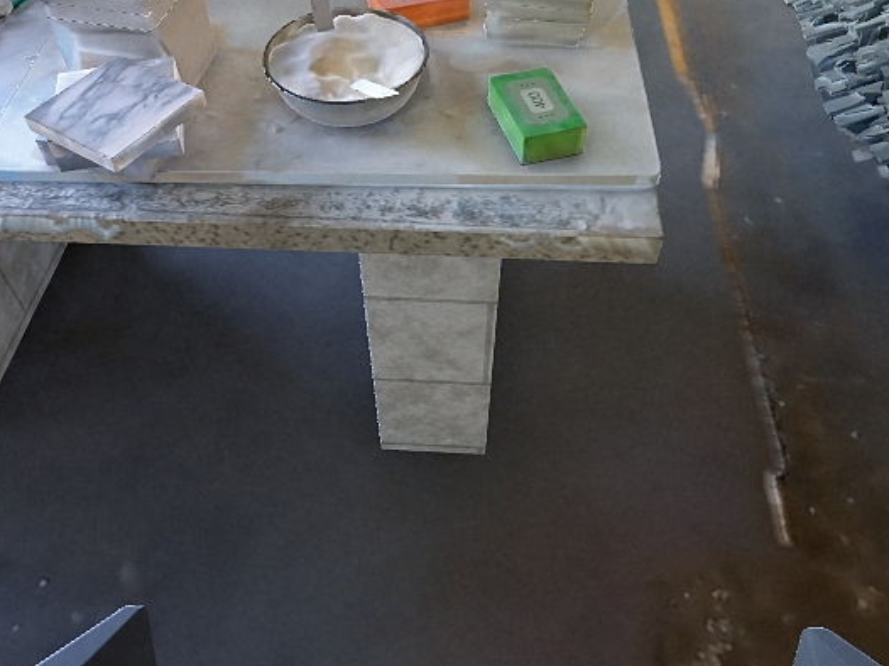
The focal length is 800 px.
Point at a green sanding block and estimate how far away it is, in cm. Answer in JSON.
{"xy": [539, 134], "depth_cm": 67.3}
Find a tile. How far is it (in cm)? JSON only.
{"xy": [122, 17], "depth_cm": 68.0}
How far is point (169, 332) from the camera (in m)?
1.639
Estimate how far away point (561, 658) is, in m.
1.223
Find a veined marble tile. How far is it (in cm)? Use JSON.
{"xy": [137, 112], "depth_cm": 63.3}
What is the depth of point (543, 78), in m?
0.723
